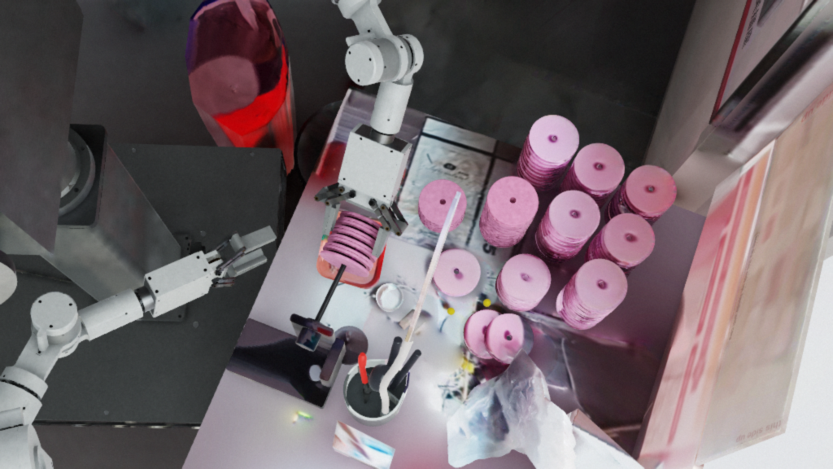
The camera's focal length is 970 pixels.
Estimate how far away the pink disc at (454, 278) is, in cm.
181.9
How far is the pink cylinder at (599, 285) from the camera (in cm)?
159.9
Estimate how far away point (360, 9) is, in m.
1.375
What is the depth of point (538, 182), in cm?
178.8
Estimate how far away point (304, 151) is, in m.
2.177
